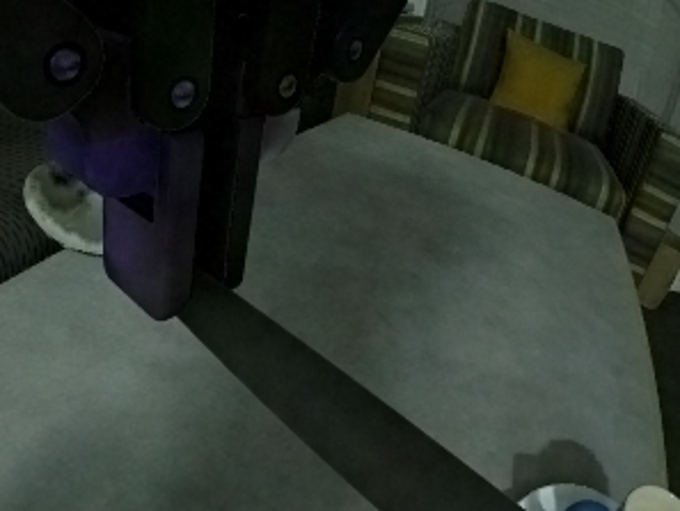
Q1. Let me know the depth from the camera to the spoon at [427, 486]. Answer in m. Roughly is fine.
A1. 0.07

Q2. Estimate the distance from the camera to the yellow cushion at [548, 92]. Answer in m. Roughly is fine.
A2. 1.46

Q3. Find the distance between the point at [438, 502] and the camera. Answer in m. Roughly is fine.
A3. 0.07

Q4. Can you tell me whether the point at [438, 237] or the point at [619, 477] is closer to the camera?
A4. point at [619, 477]

